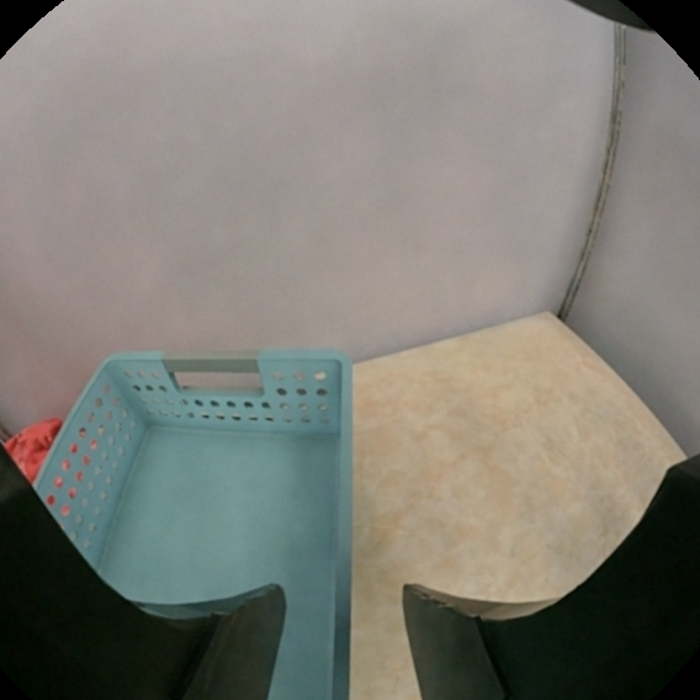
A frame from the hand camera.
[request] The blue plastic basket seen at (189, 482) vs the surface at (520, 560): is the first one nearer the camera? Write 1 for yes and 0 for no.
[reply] 1
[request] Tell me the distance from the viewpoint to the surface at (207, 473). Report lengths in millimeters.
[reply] It's about 223 mm away.
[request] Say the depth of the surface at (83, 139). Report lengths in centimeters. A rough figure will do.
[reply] Roughly 19 cm.
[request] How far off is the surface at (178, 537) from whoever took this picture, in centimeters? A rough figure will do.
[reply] Roughly 18 cm.
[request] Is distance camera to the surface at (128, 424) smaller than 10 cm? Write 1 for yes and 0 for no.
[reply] 0
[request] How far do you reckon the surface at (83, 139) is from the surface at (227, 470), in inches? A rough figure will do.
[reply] About 14 in apart.
